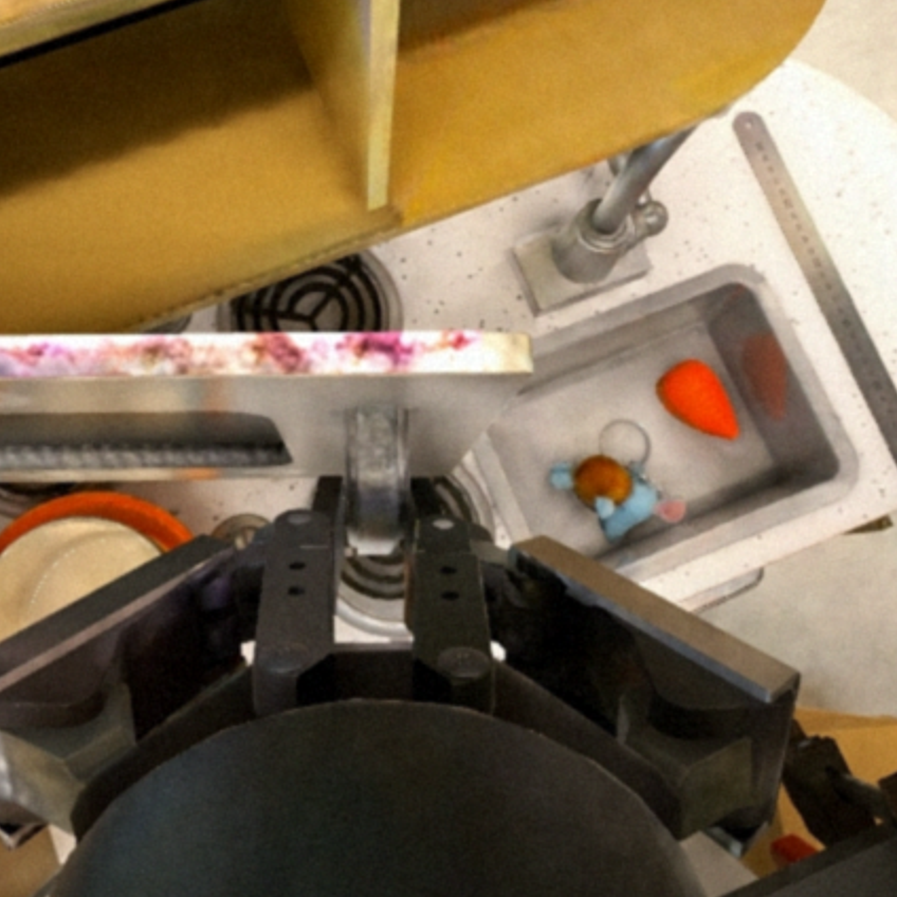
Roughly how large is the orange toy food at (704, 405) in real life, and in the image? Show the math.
True size ≈ 7.3 cm
Endpoints: (669, 370), (735, 436)
Size in pixels = √((735 - 669)² + (436 - 370)²) = 93 px
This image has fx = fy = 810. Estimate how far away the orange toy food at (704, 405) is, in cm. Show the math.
Depth = focal length · true size / size in pixels = 810 · 7.3 / 93 = 63.6 cm
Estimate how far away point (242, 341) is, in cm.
16.7
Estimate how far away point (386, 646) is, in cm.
14.2
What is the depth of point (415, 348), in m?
0.17
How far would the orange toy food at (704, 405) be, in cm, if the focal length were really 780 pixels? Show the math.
Depth = focal length · true size / size in pixels = 780 · 7.3 / 93 = 61.2 cm
